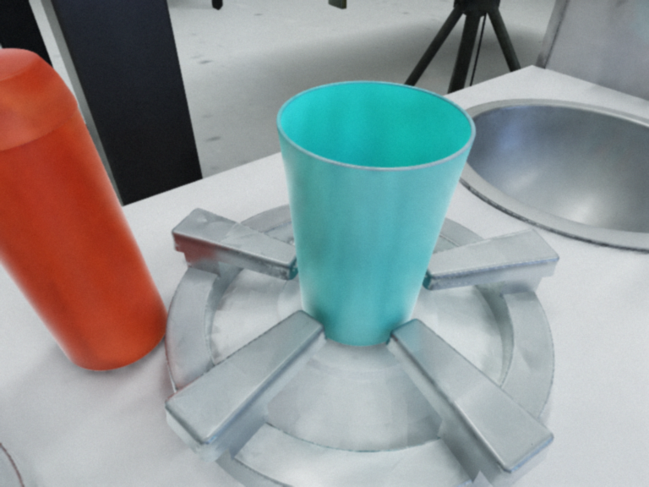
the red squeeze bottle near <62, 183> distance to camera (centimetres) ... 10.8
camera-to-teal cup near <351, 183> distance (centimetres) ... 9.7
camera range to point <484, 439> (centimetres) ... 10.6
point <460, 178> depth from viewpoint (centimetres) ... 23.9
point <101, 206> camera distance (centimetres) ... 12.0
